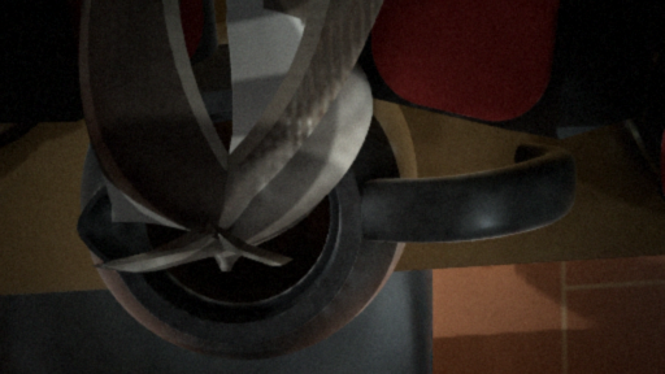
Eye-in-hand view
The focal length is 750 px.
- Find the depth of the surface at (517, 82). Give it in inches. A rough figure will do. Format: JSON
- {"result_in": 4}
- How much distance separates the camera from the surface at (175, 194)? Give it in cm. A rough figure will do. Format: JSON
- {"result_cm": 8}
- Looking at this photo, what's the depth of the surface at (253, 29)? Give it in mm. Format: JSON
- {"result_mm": 179}
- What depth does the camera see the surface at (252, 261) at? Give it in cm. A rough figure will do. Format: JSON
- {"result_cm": 38}
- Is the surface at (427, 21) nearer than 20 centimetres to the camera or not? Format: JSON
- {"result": true}
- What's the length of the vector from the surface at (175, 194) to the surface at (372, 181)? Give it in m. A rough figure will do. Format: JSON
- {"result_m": 0.18}
